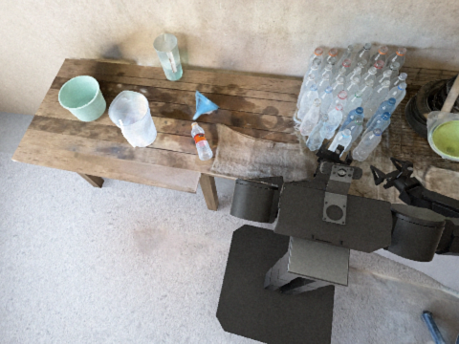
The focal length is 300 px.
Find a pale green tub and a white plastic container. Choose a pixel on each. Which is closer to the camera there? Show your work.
Pale green tub: pixel (75, 96), depth ≈ 162.4 cm
White plastic container: pixel (125, 111), depth ≈ 144.2 cm
Depths: 144.2 < 162.4
Closer to the camera: white plastic container
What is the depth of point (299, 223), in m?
0.734
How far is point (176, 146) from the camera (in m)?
1.487
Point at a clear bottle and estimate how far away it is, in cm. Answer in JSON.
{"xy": [374, 139], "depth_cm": 117.4}
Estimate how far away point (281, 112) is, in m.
1.497
